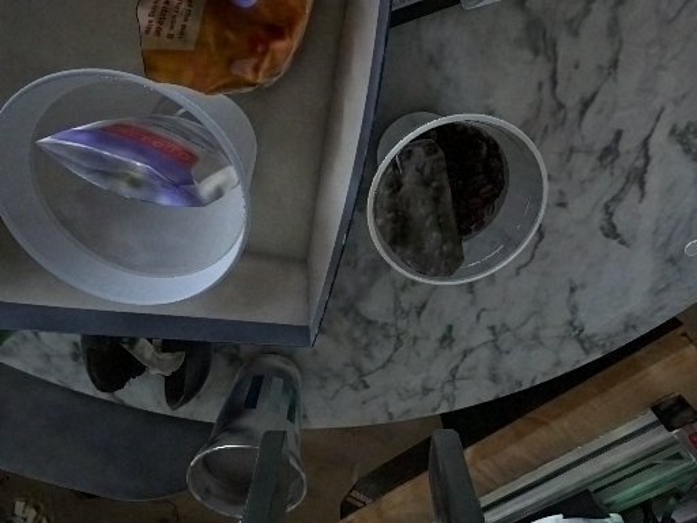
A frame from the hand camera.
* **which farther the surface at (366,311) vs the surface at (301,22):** the surface at (366,311)
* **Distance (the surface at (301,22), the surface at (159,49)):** 0.080 m
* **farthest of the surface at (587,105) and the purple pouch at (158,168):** the surface at (587,105)
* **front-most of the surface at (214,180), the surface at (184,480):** the surface at (214,180)
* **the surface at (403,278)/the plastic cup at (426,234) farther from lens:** the surface at (403,278)
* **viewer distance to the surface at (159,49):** 0.218 m
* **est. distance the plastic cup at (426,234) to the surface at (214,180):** 0.128 m
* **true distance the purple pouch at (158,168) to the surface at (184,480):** 0.408 m
